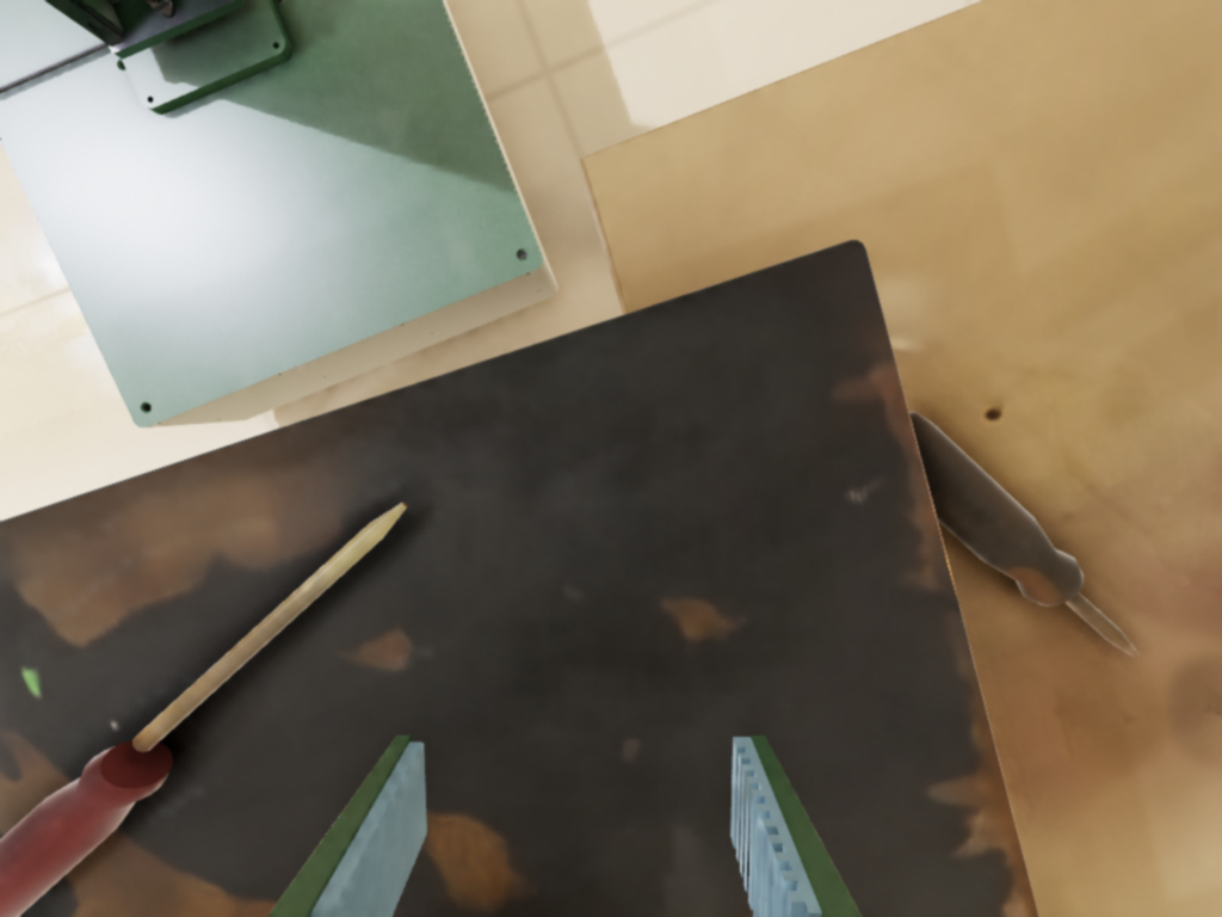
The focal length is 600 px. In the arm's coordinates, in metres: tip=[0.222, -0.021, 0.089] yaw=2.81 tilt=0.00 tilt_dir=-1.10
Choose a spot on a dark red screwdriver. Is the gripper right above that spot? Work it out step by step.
Dark red screwdriver: pixel (32, 849)
Going straight down, the gripper lands at: (590, 670)
Gap right in the image ≈ -0.161 m
Gap up in the image ≈ -0.043 m
Image right, in the arm's axes = (cos(yaw), sin(yaw)) = (cos(2.81), sin(2.81)) = (-0.946, 0.326)
Image up, in the arm's axes = (-sin(yaw), cos(yaw)) = (-0.326, -0.946)
Move = gap right × image right + gap up × image up = -0.161 × (-0.946, 0.326) + (-0.043) × (-0.326, -0.946) = (0.166, -0.012) m
Goal = tip + move = (0.222, -0.021) + (0.166, -0.012) = (0.388, -0.033) m
Length of the move = √(0.166² + (-0.012)²) = 0.166 m
Lined up (within 0.02 m)? 0.166 ≥ 0.02, so no
